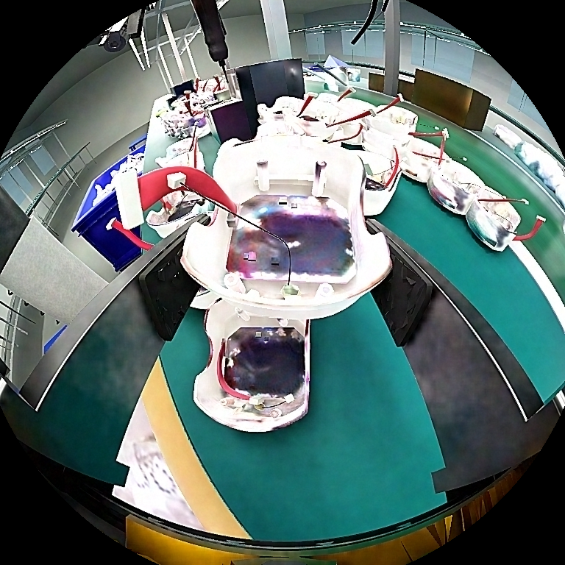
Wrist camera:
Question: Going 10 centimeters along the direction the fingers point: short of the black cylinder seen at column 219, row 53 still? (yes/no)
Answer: yes

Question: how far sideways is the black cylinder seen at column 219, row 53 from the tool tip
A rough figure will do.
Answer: left: 12 centimeters

